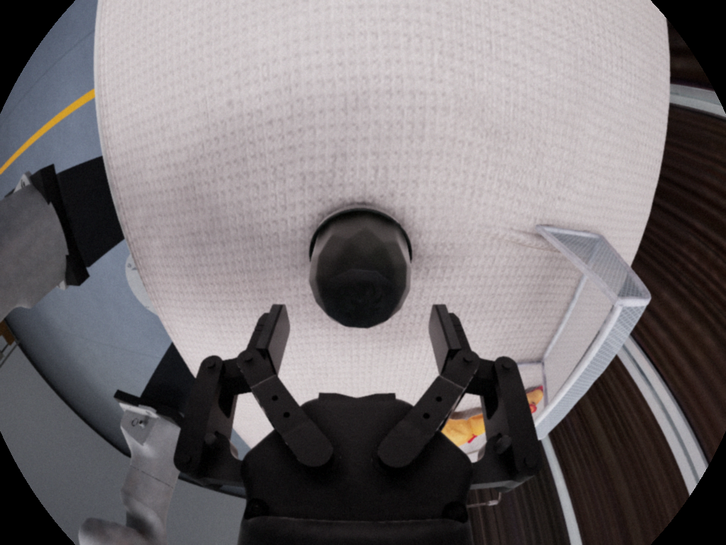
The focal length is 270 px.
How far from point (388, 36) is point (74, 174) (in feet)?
1.336

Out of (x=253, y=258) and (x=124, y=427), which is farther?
(x=124, y=427)

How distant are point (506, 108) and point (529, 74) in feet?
0.132

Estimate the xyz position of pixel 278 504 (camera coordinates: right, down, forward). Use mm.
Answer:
(-27, 73, 62)

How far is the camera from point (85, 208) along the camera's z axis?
229mm

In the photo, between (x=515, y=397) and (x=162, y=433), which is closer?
(x=515, y=397)

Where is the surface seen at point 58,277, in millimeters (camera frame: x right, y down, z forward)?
(-424, 7, 207)

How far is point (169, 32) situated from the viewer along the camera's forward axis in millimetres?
121

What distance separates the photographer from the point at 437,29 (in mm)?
135

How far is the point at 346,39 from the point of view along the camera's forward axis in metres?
0.142

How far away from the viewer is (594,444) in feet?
1.449

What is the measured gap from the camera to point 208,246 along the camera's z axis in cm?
23.0

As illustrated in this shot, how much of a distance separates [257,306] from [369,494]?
0.233m

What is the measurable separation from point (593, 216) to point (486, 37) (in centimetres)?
20.2

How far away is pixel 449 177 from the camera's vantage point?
198 mm

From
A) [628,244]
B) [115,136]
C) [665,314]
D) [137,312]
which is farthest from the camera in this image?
[137,312]

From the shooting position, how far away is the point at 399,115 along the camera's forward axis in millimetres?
173
